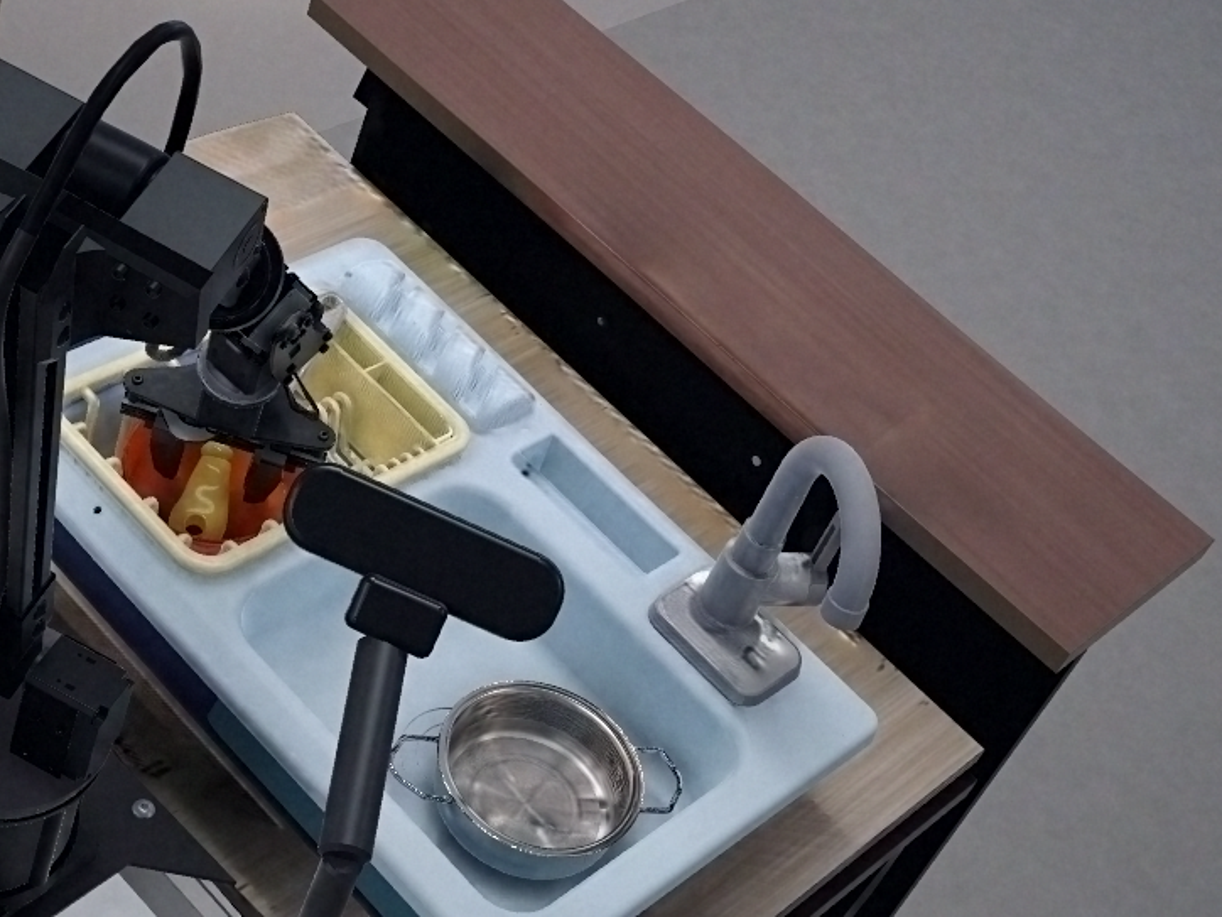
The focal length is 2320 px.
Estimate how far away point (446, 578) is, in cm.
70.2
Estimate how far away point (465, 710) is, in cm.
110.2
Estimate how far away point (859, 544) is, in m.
1.018
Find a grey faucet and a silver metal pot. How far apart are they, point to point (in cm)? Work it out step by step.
Grey faucet: at (782, 575), depth ≈ 113.2 cm
Silver metal pot: at (552, 759), depth ≈ 113.5 cm
Difference in the image plane ≈ 14.3 cm
Depth difference = 113.5 - 113.2 = 0.3 cm
Distance = sqrt(difference in the image plane^2 + depth difference^2) = sqrt(14.3^2 + 0.3^2) = 14.3 cm
